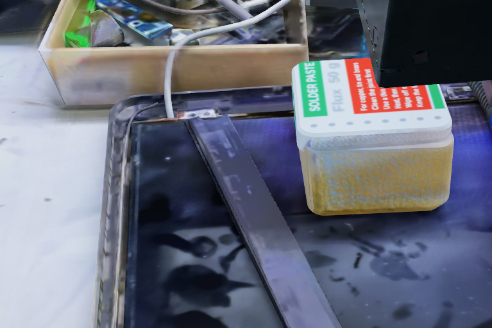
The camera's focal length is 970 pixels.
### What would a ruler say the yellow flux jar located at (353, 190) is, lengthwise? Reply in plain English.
I'd put the yellow flux jar located at (353, 190) at 5.1 cm.

